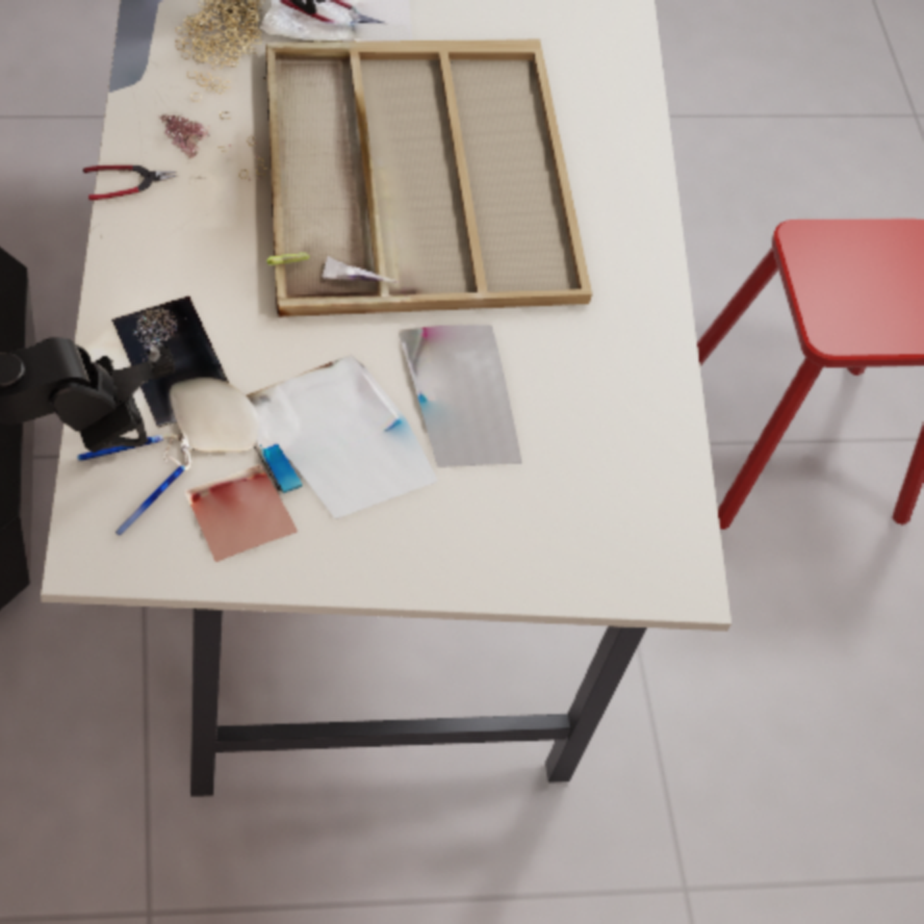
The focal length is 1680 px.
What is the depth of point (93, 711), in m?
2.604
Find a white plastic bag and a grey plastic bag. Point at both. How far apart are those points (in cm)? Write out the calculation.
White plastic bag: pixel (362, 426), depth ≈ 207.6 cm
Grey plastic bag: pixel (466, 378), depth ≈ 211.9 cm
Difference across the image ≈ 14.6 cm
Depth difference = 211.9 − 207.6 = 4.3 cm
Straight-line distance = √(difference across the image² + depth difference²) = √(14.6² + 4.3²) = 15.2 cm
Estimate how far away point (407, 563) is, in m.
1.976
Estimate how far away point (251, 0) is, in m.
2.474
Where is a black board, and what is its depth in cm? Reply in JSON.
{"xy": [197, 355], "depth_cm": 212.0}
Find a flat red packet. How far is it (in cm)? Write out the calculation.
Pixel: (224, 509)
Edges: (200, 526), (279, 497)
Apparent span = √((279 − 200)² + (526 − 497)²) = 84 px
Actual span ≈ 10.2 cm
Distance from the camera = focal length × actual span / apparent span = 1680 × 10.2 / 84 = 204.0 cm
